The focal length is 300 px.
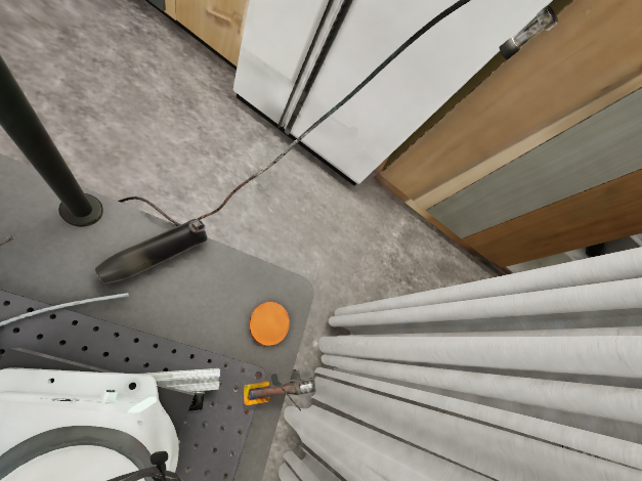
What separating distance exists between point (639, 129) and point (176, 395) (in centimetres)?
157.1

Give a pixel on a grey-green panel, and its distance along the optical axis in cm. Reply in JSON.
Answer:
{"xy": [540, 181], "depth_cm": 135.5}

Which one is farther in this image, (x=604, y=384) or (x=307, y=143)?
(x=307, y=143)

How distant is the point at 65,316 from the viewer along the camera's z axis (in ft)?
1.246

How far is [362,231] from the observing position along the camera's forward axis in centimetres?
174.2

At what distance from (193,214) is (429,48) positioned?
1.174 metres

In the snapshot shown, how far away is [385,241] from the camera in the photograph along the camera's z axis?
178.4 cm

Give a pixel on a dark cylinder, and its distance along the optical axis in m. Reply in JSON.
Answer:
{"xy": [133, 259], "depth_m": 0.411}

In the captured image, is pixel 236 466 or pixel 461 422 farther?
pixel 461 422

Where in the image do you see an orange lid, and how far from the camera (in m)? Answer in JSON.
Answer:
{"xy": [267, 315], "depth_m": 0.491}

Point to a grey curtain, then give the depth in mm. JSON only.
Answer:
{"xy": [518, 464], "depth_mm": 541}

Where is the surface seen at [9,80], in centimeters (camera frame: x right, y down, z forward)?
(-23.1, -11.9, 22.0)

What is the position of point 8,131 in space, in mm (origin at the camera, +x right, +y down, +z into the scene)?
(-269, -94, 255)

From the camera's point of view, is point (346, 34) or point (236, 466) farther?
point (346, 34)

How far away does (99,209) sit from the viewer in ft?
1.444

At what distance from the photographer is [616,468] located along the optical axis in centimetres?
40.7

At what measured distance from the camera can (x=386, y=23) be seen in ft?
3.359

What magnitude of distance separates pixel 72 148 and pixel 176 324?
132.4 cm

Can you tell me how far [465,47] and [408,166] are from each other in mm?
690

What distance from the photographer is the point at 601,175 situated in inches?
47.91

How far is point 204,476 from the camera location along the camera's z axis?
38.5cm
